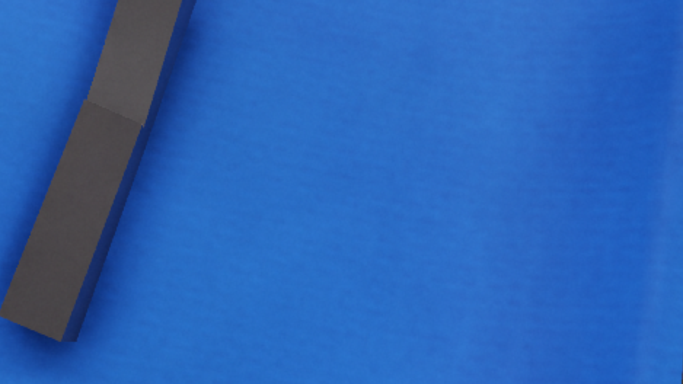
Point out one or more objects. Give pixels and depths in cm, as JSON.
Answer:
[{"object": "dark bar", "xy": [112, 127], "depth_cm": 21.9}]

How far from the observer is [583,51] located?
22.8 centimetres

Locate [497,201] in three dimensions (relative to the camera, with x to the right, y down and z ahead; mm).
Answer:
(21, 1, 226)

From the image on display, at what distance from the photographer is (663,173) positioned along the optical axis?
8.45 inches

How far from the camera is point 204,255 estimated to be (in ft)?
0.728

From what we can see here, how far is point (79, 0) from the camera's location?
8.99 inches

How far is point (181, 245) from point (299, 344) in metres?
0.021

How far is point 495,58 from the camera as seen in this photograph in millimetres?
232

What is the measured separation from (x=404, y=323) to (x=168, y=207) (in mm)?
35

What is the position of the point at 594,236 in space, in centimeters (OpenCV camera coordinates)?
(3.3, 0.6, 21.8)

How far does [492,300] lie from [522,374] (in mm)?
11

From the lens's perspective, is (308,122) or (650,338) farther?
(308,122)

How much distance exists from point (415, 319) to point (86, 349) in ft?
0.144

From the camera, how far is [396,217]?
0.227 metres

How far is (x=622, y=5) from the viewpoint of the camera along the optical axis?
228 mm

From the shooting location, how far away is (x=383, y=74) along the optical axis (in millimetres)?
232
